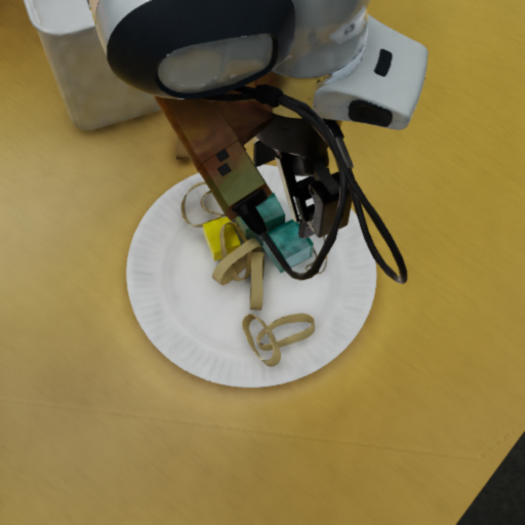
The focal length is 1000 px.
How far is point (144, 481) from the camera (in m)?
0.825
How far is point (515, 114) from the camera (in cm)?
100.2
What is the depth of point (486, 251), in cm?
93.0
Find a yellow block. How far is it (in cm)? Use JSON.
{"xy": [212, 232], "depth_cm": 91.1}
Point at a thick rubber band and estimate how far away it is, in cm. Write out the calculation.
Position in the image: (223, 280)
Edge pixels: (216, 281), (257, 240)
Size in pixels = √((257 − 216)² + (281 − 240)²) = 58 px
True size ≈ 5.3 cm
Depth = focal length × true size ÷ size in pixels = 1000 × 5.3 ÷ 58 = 91.4 cm
